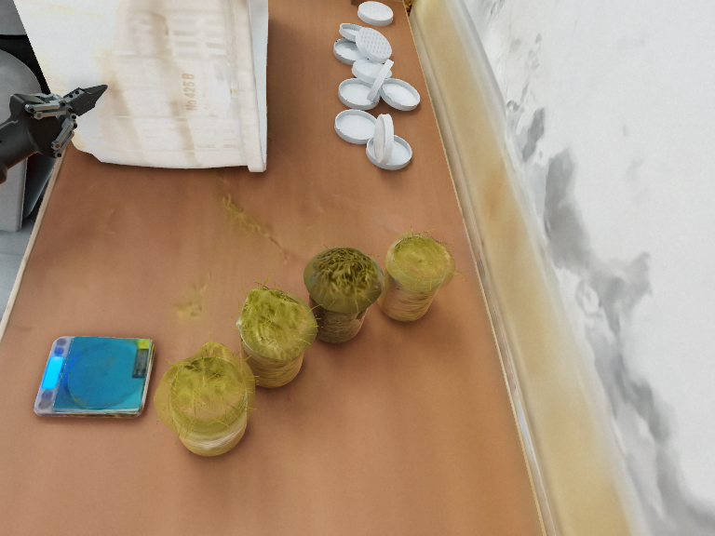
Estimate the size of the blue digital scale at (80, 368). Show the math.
Physical size ≈ 12.8 cm
Edges: (42, 375), (149, 378)
Apparent size = √((149 − 42)² + (378 − 375)²) = 107 px
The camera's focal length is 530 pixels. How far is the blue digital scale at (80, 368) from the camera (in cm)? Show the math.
Distance = focal length × physical size ÷ apparent size = 530 × 12.8 ÷ 107 = 63.4 cm
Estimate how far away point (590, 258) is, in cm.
66.6
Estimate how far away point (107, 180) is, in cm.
87.6
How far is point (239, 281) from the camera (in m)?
0.81
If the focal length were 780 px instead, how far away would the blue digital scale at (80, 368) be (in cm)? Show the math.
Distance = focal length × physical size ÷ apparent size = 780 × 12.8 ÷ 107 = 93.3 cm
